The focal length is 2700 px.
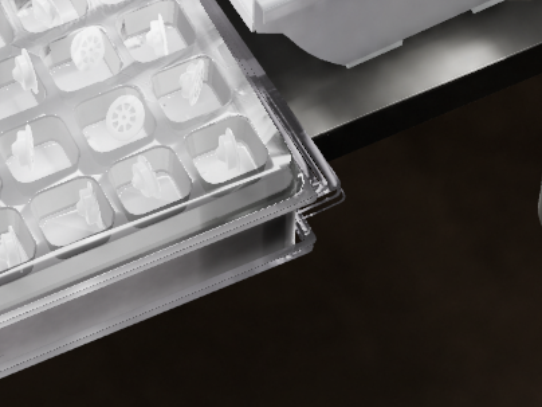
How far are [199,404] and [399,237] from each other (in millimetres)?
263

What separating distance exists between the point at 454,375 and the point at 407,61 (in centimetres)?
75.2

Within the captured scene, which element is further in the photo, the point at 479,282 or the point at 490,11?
the point at 479,282

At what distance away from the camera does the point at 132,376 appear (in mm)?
2470

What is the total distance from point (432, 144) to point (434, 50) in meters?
0.85

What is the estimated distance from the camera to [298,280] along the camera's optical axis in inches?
99.68

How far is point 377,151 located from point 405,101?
86.7 cm

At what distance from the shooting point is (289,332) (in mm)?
2499

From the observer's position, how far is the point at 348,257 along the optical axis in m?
2.55

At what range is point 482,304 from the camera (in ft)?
8.26

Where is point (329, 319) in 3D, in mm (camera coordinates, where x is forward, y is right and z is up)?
(2507, 54, -107)

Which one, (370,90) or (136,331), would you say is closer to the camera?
(370,90)

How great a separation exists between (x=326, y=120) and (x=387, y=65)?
60mm

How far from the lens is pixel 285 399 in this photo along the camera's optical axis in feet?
8.06

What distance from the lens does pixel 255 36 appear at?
1.78 metres

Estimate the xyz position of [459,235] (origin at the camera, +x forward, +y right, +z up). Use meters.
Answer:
(2.562, 0.178, -0.030)

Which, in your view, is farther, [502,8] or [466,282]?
[466,282]

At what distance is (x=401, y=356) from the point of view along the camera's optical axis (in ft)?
8.15

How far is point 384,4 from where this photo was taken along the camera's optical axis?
1.72 m

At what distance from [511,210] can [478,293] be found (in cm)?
10.2

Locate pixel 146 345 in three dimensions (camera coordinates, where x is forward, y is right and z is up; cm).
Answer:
(248.9, -11.4, -13.1)
